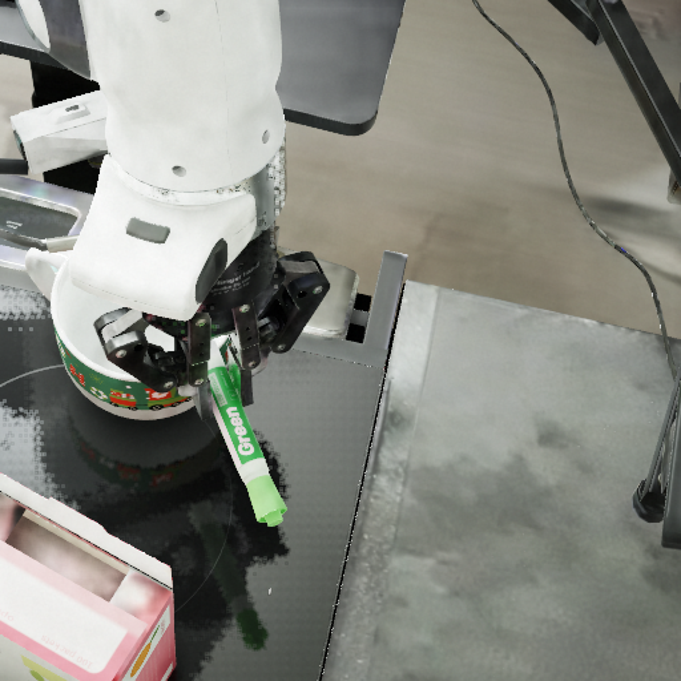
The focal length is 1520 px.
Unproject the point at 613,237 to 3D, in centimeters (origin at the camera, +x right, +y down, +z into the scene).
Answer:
(40.9, -15.4, 228.0)

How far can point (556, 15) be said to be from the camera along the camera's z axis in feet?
8.137

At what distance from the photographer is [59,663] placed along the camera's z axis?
32.08 inches

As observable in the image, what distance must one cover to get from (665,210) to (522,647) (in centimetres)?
141.8

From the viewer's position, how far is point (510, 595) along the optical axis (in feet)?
3.346

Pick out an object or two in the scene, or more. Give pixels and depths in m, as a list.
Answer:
- green marker (228, 403): 0.914 m

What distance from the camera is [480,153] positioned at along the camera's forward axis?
2333mm

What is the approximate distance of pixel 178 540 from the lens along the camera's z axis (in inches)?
39.83

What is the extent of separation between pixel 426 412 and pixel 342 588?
0.476 ft

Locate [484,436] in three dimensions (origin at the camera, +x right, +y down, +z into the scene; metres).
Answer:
(0.102, 0.068, 1.075)

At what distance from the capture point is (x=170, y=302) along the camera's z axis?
71.8cm

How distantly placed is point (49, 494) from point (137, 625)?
0.715 ft

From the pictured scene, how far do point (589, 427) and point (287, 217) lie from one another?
1213mm

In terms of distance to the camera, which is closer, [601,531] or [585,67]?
[601,531]

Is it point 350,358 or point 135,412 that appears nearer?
point 135,412

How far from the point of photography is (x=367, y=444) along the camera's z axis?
1.058m

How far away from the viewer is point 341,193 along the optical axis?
227.5cm

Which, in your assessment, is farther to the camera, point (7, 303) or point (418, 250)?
point (418, 250)
